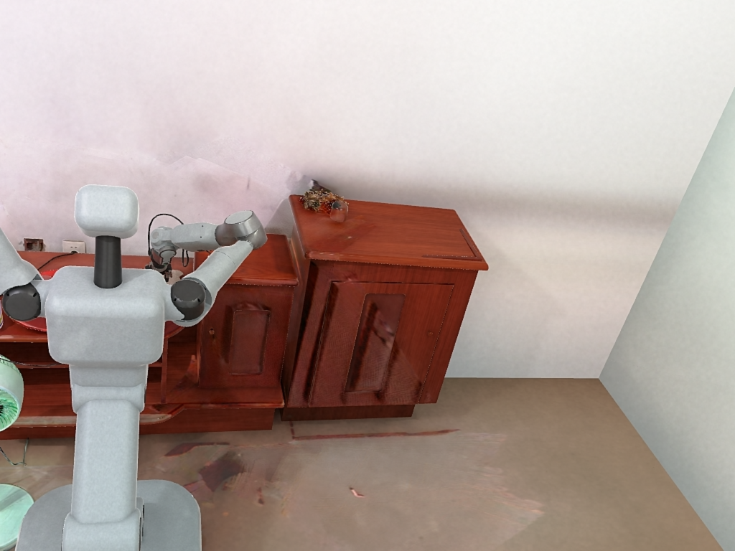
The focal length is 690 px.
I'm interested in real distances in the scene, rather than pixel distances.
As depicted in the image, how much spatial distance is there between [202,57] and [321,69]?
442 mm

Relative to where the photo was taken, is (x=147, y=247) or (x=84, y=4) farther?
(x=147, y=247)

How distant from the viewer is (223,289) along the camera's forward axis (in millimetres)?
2656

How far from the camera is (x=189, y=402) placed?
111.41 inches

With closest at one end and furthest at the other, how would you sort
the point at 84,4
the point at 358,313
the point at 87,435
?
1. the point at 87,435
2. the point at 84,4
3. the point at 358,313

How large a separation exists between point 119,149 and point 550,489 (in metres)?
2.357

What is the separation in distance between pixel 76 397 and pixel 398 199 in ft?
5.209

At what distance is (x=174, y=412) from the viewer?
2.778m

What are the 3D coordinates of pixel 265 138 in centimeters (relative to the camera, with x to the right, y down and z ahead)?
(-40.4, -54.6, 275.9)

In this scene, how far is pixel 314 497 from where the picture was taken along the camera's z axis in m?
2.880

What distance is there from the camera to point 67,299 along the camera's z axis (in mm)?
1786

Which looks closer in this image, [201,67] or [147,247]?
[201,67]

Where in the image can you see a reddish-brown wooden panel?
(354, 360)

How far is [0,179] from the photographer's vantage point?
8.672 ft

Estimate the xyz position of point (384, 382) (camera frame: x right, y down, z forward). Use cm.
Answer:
(7.3, 46.3, 301.7)

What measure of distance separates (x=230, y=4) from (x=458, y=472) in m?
2.167

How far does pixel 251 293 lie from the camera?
2.696m

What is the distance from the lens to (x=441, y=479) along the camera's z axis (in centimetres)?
308.8
